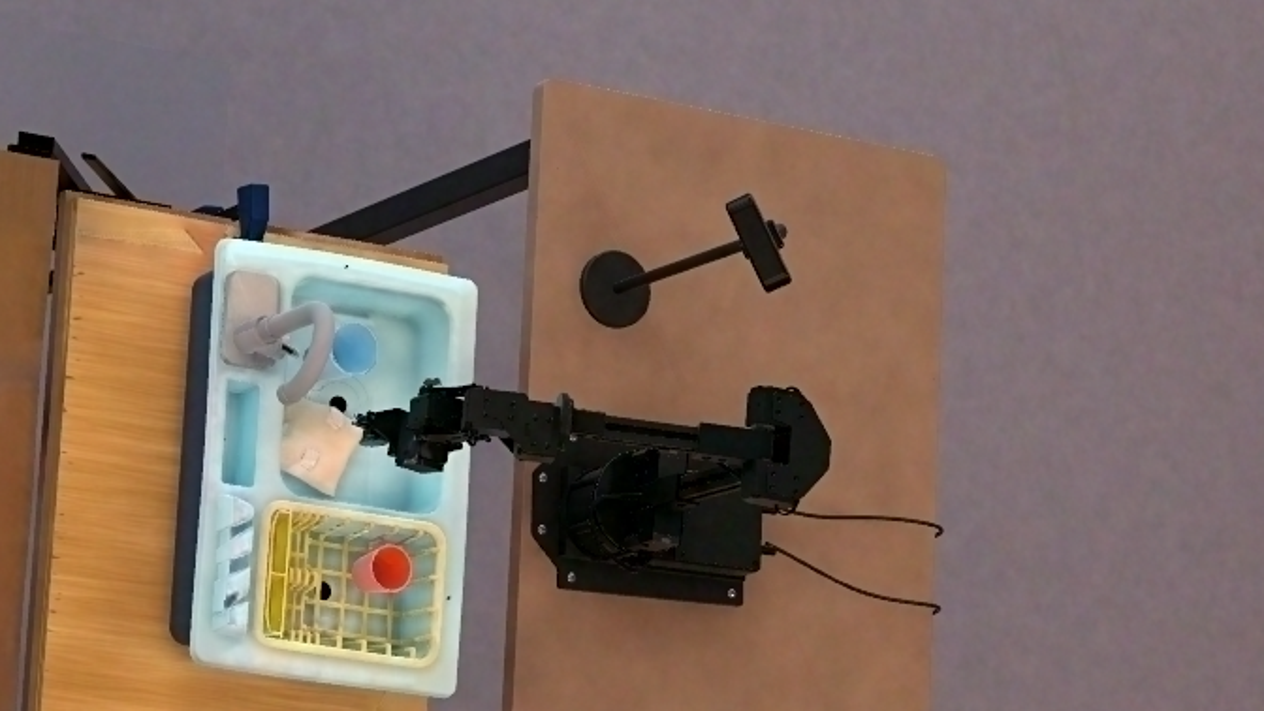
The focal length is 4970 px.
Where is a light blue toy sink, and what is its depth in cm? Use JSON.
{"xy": [269, 309], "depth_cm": 448.1}
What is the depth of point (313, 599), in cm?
451.9
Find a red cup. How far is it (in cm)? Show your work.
Pixel: (371, 570)
Edges: (352, 568), (411, 568)
Apparent span = 411 − 352 = 59 px
Real span ≈ 5.5 cm
Distance from the camera = focal length × real span ÷ apparent span = 4970 × 5.5 ÷ 59 = 463.3 cm
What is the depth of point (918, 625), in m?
4.906
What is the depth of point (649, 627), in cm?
475.2
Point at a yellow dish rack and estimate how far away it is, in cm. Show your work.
Pixel: (269, 557)
Edges: (339, 657), (360, 511)
Apparent span = √((360 − 339)² + (657 − 511)²) = 148 px
Real span ≈ 13.5 cm
Distance from the camera = focal length × real span ÷ apparent span = 4970 × 13.5 ÷ 148 = 453.3 cm
